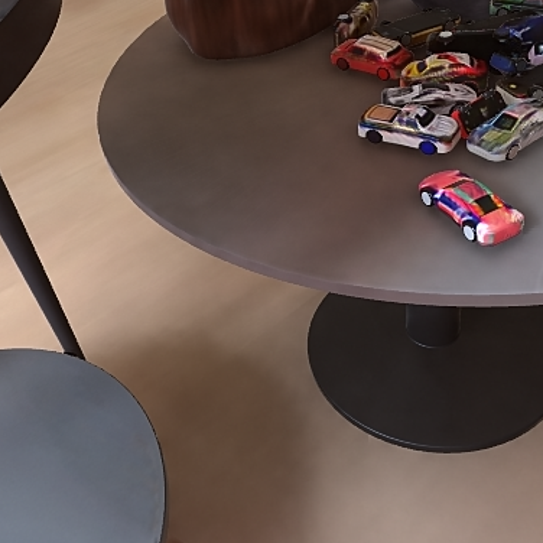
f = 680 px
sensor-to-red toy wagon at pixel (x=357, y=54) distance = 54.5 cm
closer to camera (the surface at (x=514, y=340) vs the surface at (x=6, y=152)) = The surface at (x=514, y=340)
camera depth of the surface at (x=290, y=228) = 42.4 cm
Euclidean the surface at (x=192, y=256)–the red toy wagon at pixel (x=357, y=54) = 53.0 cm
